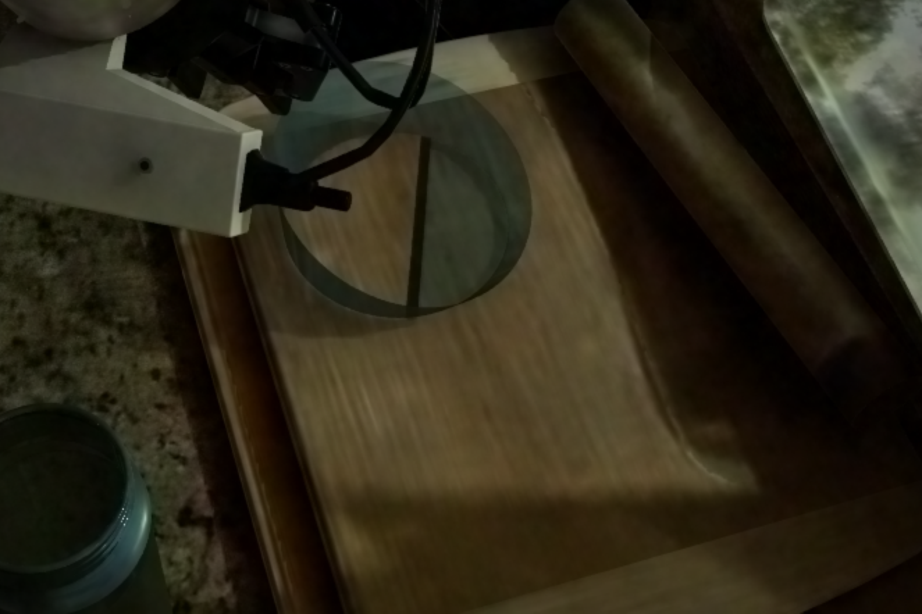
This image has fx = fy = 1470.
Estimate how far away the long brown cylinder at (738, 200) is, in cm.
73.5
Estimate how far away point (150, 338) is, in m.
0.768
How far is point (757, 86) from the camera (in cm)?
84.4
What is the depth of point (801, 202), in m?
0.825
